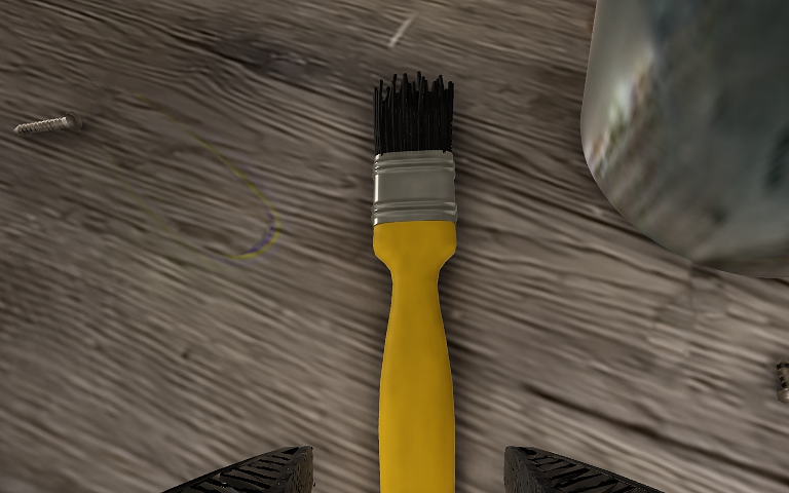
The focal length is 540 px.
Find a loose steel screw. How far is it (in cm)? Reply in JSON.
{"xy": [71, 117], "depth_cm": 19.4}
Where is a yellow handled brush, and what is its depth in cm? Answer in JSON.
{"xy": [418, 136], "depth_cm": 17.9}
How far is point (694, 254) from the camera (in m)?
0.165
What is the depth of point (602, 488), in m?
0.093
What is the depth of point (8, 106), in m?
0.206
